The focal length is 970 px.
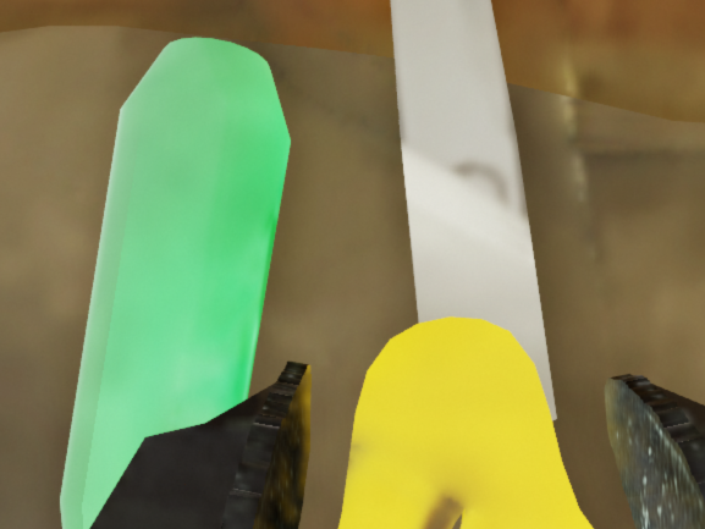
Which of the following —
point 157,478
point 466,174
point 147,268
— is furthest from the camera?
point 466,174

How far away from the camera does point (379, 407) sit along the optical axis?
136mm

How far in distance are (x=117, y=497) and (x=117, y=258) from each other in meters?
0.049

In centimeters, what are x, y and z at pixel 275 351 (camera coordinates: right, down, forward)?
(-1.1, 1.3, 14.5)

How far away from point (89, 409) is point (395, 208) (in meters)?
0.054

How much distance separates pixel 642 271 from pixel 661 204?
0.011 m

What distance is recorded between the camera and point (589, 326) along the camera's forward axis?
143 mm

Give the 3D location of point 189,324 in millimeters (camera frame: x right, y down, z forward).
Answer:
(-21, 8, 126)

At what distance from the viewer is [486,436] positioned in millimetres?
134

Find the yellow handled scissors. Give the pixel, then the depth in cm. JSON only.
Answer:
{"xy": [469, 400], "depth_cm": 13.5}

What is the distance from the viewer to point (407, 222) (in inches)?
5.86

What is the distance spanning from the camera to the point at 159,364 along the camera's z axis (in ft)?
0.408

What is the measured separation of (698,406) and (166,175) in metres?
0.073

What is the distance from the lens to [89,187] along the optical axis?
0.503ft

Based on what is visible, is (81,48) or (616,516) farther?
(81,48)

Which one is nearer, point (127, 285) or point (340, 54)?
point (127, 285)

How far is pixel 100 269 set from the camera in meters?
0.132

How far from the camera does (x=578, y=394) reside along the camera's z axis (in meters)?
0.141
